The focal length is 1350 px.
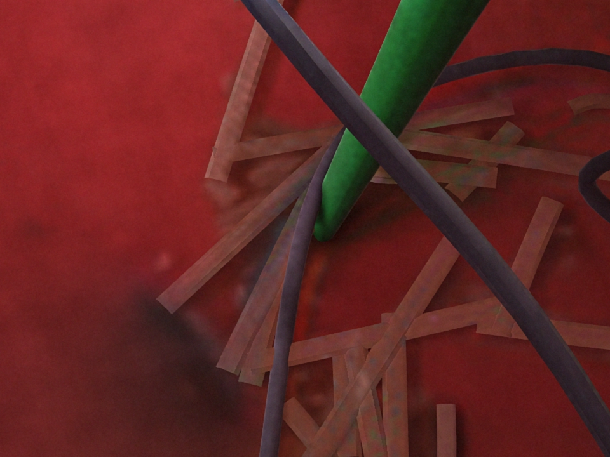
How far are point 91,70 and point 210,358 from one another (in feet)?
0.562

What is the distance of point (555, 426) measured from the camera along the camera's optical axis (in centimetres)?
62.3

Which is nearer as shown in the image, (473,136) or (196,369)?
(196,369)

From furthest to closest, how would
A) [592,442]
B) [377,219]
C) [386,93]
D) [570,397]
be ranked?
[377,219] > [592,442] > [386,93] > [570,397]

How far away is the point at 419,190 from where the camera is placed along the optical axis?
336 mm

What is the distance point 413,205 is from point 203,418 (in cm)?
14.8

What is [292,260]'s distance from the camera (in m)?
0.641

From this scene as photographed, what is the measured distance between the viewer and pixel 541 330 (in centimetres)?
35.1

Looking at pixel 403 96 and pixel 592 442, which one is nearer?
pixel 403 96

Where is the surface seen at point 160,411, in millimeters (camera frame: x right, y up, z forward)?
(-68, -86, 632)

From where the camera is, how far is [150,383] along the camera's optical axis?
2.091 feet

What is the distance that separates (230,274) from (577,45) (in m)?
0.219

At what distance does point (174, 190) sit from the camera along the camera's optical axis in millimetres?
676

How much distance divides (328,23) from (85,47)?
0.422ft

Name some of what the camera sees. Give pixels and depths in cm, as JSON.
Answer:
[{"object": "scrap strip", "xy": [448, 423], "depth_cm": 62.0}, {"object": "thin hose", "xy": [440, 200], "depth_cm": 33.7}]

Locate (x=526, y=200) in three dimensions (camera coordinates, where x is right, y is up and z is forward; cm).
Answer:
(11.0, 1.4, 66.9)

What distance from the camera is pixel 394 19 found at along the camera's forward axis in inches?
21.64

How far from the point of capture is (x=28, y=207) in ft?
2.215
